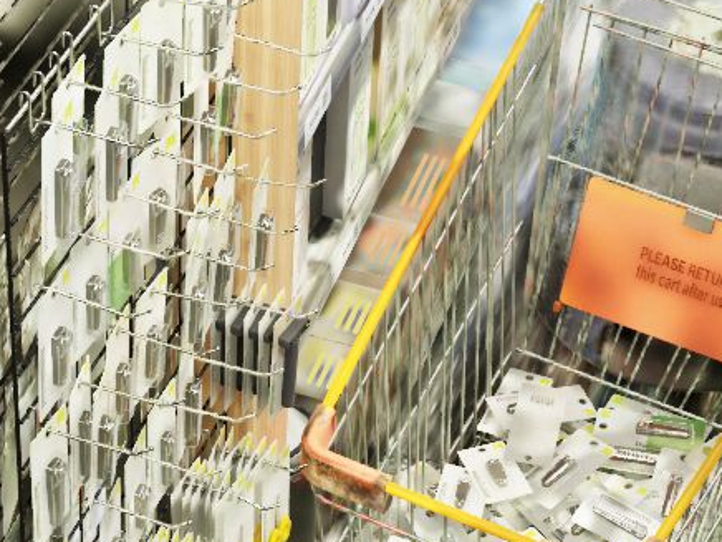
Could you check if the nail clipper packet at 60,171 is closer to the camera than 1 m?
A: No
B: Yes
A: No

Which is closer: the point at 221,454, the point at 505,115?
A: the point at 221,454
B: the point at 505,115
A: the point at 221,454

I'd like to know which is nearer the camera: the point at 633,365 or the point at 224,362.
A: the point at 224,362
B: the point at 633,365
A: the point at 224,362

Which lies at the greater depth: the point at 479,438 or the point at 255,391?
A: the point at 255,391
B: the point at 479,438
B: the point at 479,438

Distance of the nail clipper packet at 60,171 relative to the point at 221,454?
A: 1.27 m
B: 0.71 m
B: 0.71 m

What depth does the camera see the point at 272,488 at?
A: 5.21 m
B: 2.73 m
B: 2.73 m

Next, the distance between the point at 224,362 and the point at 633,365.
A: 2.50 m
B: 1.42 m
B: 1.42 m

